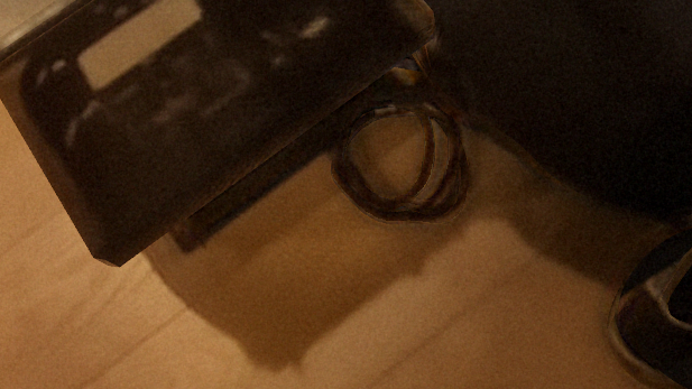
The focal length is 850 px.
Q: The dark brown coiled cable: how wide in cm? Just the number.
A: 8.7
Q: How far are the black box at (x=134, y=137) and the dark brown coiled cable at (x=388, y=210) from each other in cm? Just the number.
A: 25.2
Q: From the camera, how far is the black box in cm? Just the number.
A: 30.5
